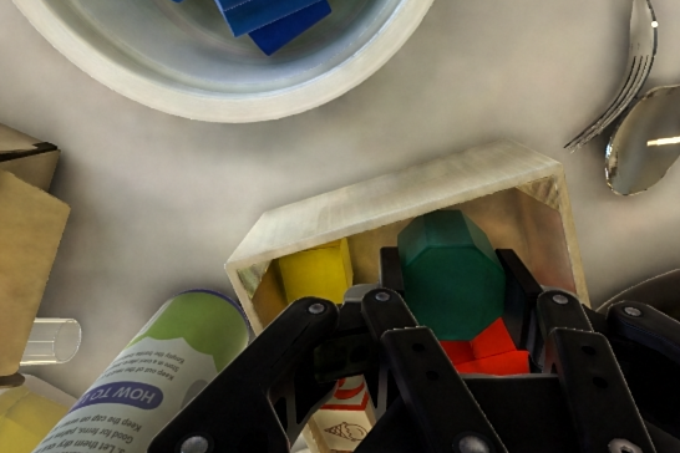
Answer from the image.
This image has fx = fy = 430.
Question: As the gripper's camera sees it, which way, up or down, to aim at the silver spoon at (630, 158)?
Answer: up

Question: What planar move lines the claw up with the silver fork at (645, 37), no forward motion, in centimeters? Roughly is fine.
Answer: right 9, up 9

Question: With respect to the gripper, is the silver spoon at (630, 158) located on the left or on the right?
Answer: right

